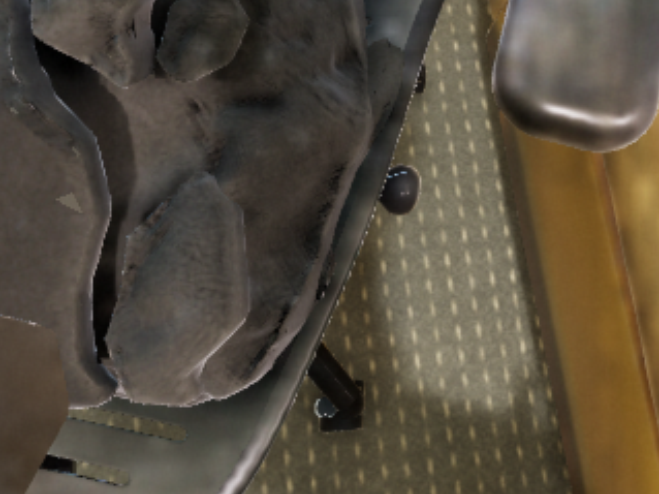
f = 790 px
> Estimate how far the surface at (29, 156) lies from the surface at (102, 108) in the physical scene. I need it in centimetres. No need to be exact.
8 centimetres
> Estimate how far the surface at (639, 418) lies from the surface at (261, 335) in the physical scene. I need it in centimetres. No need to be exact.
38 centimetres
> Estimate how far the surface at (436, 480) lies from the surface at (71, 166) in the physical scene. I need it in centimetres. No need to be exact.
68 centimetres
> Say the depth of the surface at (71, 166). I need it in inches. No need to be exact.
12 inches
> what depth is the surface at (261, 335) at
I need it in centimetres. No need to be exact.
40 centimetres
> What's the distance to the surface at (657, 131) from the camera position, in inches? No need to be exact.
21 inches
